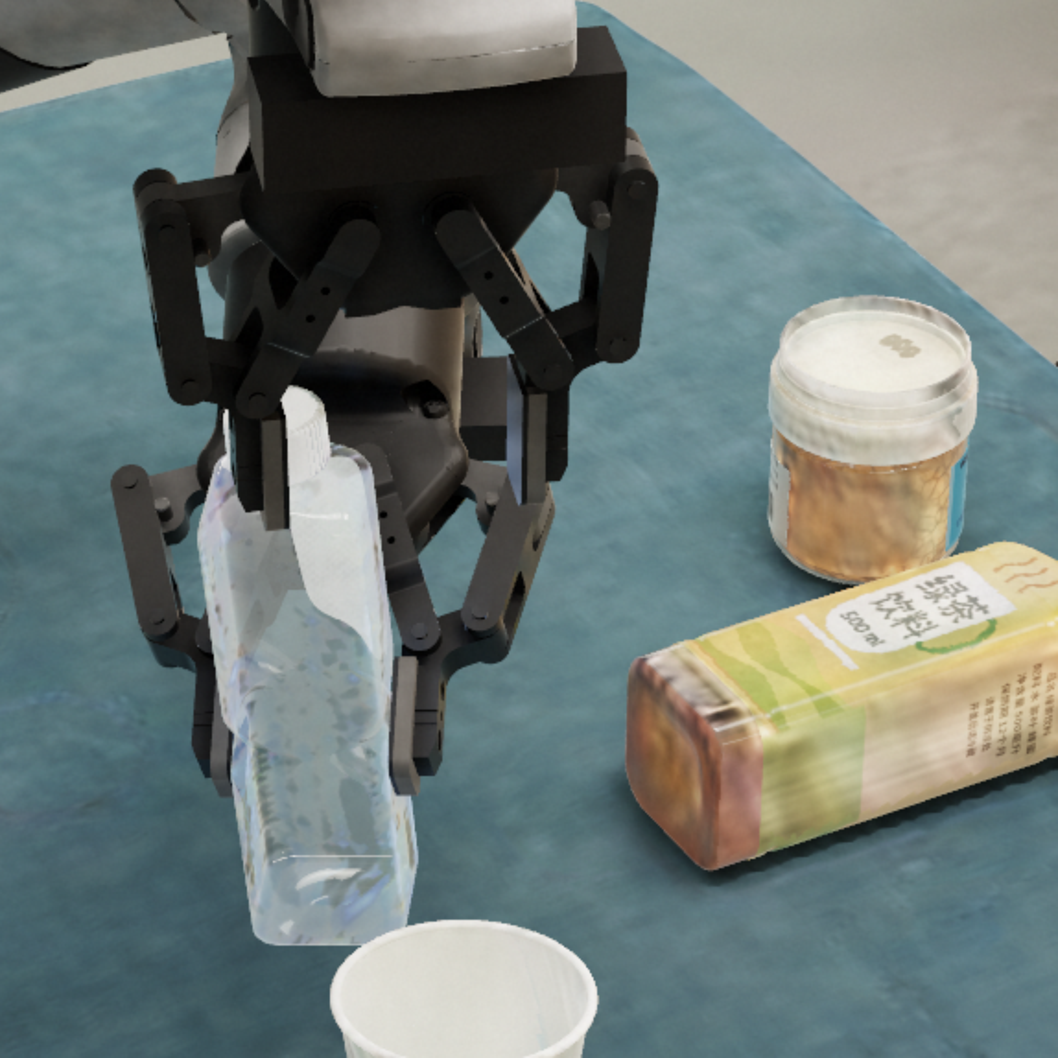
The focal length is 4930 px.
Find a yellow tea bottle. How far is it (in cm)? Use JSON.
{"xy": [889, 716], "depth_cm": 157.7}
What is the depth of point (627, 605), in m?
1.715
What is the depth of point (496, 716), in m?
1.660
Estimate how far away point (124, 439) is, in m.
1.809
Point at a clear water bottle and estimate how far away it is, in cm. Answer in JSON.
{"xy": [288, 681], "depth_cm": 143.5}
